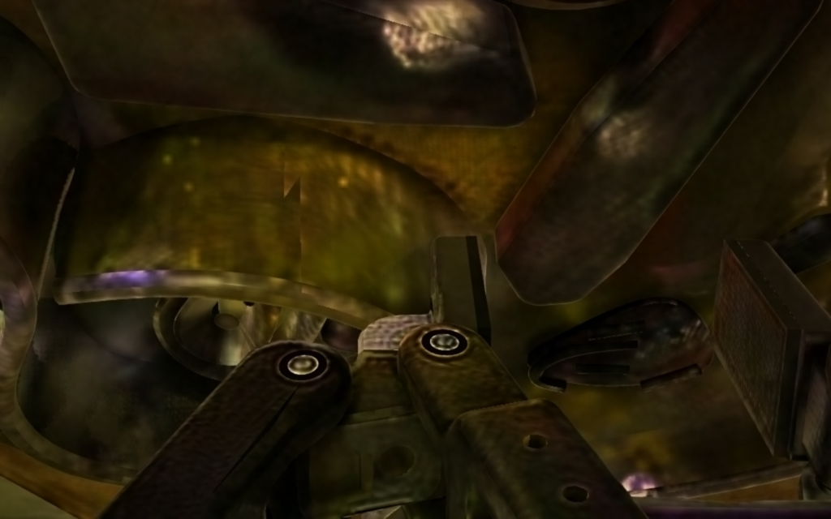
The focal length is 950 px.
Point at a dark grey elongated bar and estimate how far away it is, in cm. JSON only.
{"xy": [600, 219], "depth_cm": 20.1}
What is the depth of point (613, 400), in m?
0.280
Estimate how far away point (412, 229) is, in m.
0.198
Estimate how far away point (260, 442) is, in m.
0.105
